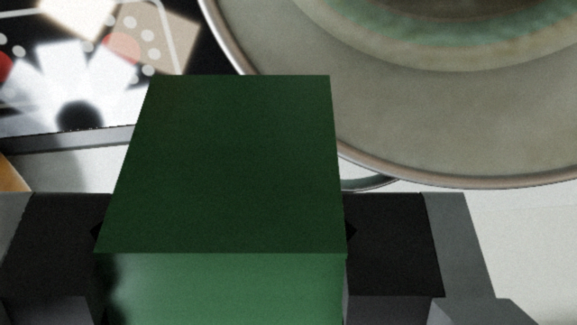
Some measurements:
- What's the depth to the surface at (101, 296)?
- 0.071m
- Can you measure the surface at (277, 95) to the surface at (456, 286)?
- 0.040m
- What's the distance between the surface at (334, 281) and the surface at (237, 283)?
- 0.010m
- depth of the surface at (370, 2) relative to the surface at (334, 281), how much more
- 0.103m
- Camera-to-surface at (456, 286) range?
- 0.066m
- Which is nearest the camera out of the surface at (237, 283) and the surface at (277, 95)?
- the surface at (237, 283)
